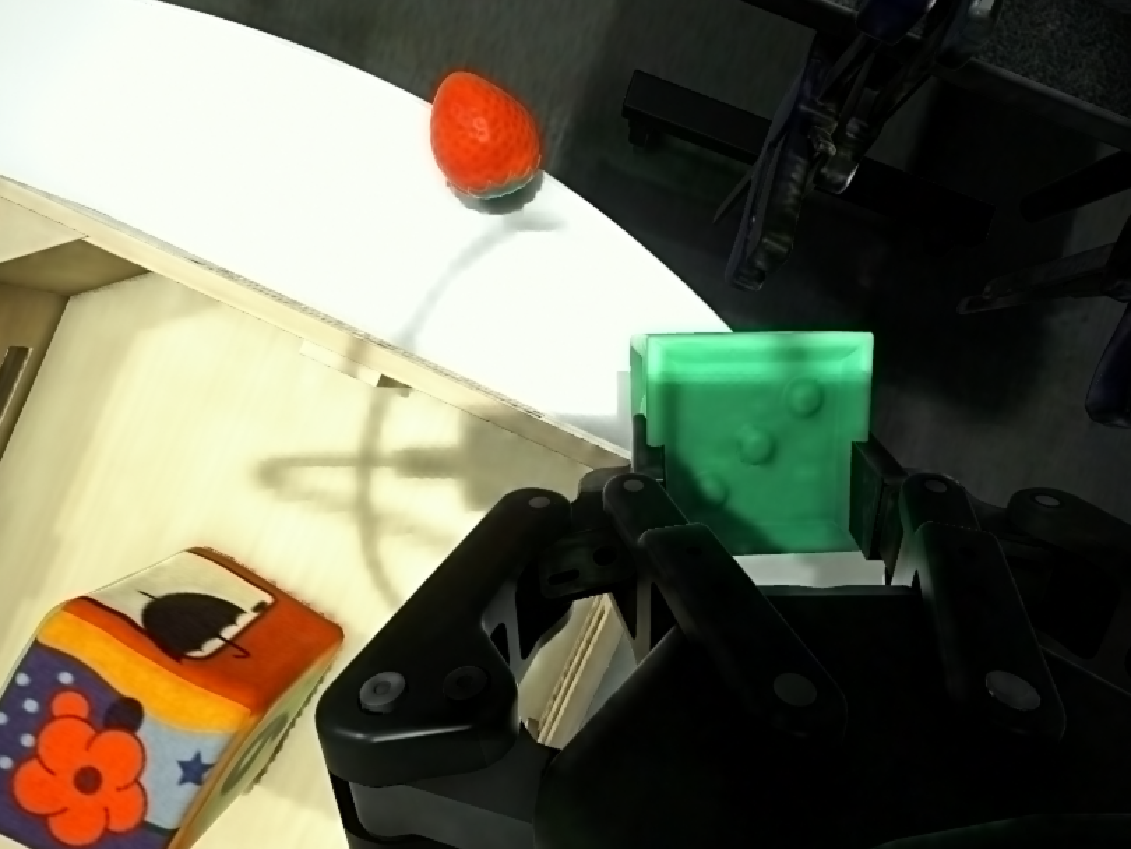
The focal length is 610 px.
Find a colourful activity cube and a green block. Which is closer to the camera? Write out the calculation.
Colourful activity cube: at (176, 722), depth ≈ 20.0 cm
Green block: at (732, 434), depth ≈ 14.7 cm
Compare the depths: 14.7 < 20.0
Closer: green block
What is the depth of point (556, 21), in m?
0.99
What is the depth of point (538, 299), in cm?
28.2
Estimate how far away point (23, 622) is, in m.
0.27
